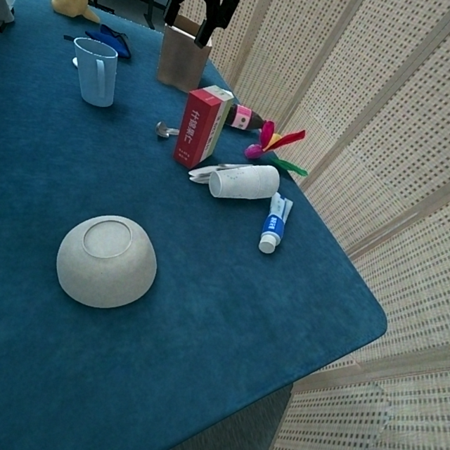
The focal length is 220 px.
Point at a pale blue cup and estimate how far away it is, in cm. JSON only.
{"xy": [92, 57], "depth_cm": 44.1}
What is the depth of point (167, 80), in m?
0.729
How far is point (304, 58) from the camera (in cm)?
130.8
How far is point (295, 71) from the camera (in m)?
1.359
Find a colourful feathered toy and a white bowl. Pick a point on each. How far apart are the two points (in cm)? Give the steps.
Colourful feathered toy: at (268, 134), depth ~ 58.4 cm
White bowl: at (93, 266), depth ~ 24.7 cm
Offset in the image plane ~ 38.5 cm
Depth offset = 58.4 - 24.7 = 33.7 cm
Distance = sqrt(offset in the image plane**2 + depth offset**2) = sqrt(38.5**2 + 33.7**2) = 51.2 cm
